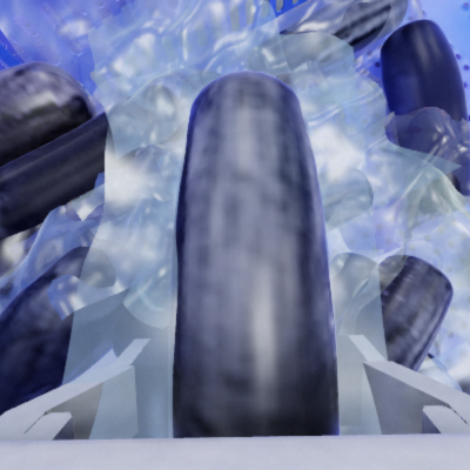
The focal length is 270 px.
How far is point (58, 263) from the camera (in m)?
0.125
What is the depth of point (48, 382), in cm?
12.3
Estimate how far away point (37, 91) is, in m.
0.140
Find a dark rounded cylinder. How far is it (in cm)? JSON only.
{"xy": [199, 243], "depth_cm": 6.3}
